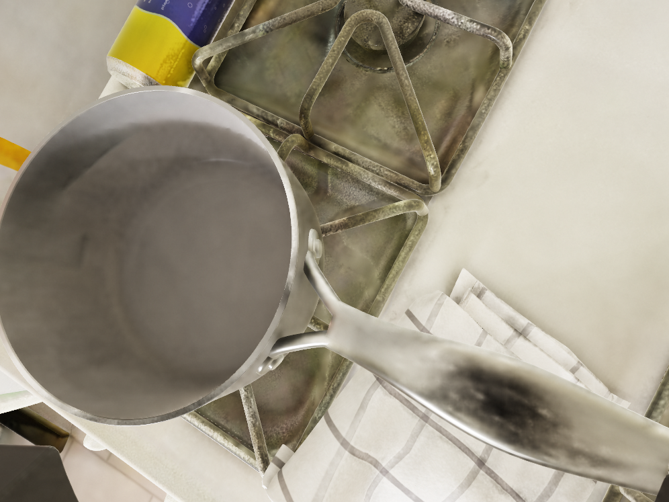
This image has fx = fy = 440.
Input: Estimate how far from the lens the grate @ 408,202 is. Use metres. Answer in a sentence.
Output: From where the picture was taken, the grate @ 408,202 is about 0.277 m away.
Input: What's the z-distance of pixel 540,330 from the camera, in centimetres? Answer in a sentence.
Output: The camera is separated from pixel 540,330 by 26.4 cm.
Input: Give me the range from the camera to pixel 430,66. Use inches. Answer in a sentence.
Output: Pixel 430,66 is at a depth of 13.5 in.
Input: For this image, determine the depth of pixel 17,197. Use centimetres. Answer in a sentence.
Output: The distance from the camera to pixel 17,197 is 23.5 cm.
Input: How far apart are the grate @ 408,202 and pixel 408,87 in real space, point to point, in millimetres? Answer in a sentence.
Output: Taking depth into account, the grate @ 408,202 and pixel 408,87 are 78 mm apart.
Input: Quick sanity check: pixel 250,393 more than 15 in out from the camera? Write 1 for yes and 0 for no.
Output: 0
